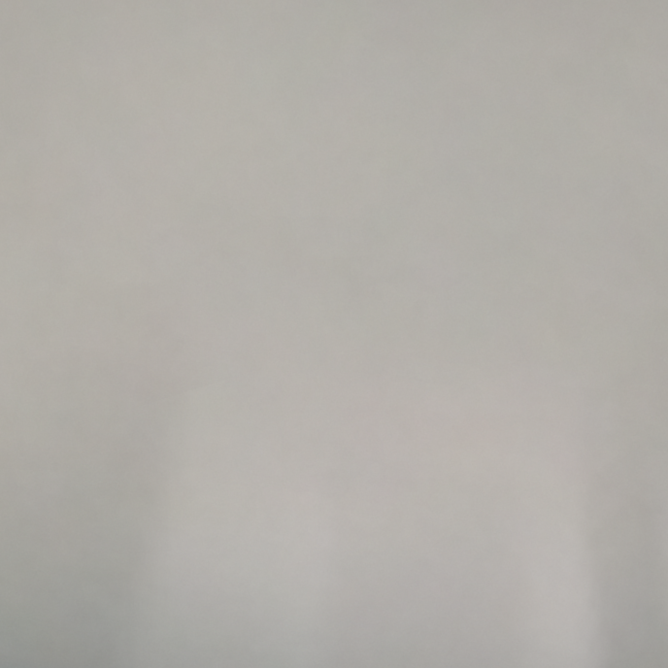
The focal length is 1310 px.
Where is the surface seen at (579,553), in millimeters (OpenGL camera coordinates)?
(62, -55, -330)

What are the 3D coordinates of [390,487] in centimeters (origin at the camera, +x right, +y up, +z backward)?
(1.4, -3.9, -33.3)

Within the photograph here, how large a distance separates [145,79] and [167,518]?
162 mm

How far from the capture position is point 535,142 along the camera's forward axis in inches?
16.90

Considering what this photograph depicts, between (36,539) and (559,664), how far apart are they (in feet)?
0.419

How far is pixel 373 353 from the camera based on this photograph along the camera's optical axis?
0.361m

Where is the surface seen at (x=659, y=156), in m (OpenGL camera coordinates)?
(0.105, 0.057, -0.435)

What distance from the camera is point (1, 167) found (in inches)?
15.03

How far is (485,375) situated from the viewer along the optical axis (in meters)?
0.363

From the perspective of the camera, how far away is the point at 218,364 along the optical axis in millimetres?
349

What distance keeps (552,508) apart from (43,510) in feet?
0.423

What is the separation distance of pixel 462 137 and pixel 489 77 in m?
0.033

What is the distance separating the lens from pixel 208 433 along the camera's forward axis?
33.4 centimetres

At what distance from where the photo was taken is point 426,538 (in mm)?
325

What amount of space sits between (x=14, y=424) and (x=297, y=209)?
0.370ft

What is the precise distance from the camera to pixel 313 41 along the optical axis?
443mm

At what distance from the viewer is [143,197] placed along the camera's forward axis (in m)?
0.384
